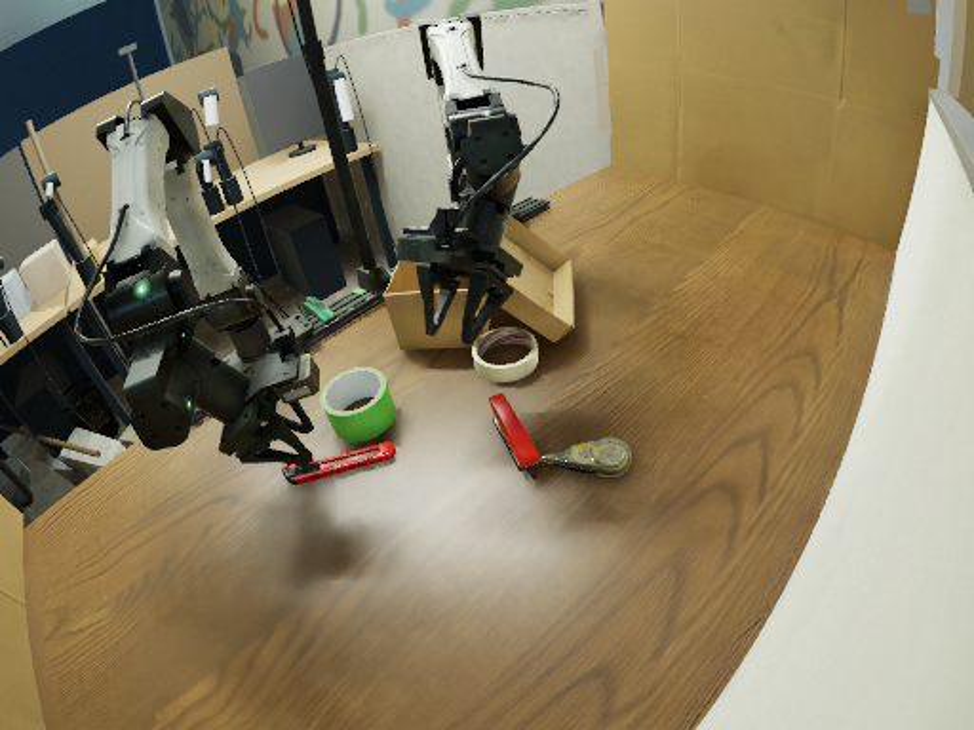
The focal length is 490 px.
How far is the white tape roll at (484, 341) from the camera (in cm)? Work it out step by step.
Physical span ~ 9.1 cm
Opposite edges: (471, 354), (538, 354)
Apparent span = 538 - 471 = 67 px
Distance from the camera = focal length * physical span / apparent span = 490 * 9.1 / 67 = 66.6 cm
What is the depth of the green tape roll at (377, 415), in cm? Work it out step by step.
Physical span ~ 8.5 cm
Opposite edges: (329, 419), (389, 389)
Apparent span = sqrt((389 - 329)**2 + (419 - 389)**2) = 67 px
Distance from the camera = focal length * physical span / apparent span = 490 * 8.5 / 67 = 62.2 cm
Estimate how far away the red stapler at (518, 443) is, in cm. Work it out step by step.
Physical span ~ 10.3 cm
Opposite edges: (490, 395), (534, 471)
Apparent span = sqrt((534 - 490)**2 + (471 - 395)**2) = 88 px
Distance from the camera = focal length * physical span / apparent span = 490 * 10.3 / 88 = 57.4 cm
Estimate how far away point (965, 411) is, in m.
0.119
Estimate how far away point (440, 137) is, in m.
1.765
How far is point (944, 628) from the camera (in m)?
0.066
